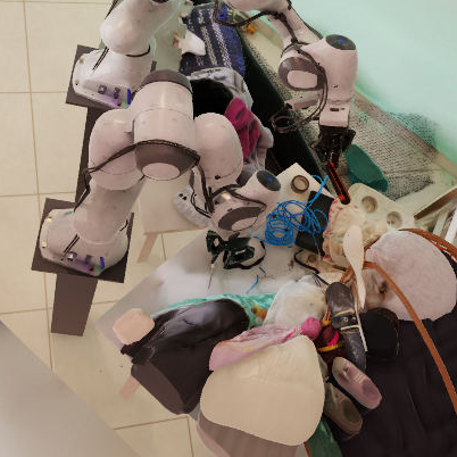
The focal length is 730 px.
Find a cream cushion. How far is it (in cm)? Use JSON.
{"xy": [279, 404], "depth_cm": 158.5}
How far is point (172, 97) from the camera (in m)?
1.347
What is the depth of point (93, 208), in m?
1.554
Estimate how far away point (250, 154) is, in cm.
243.6
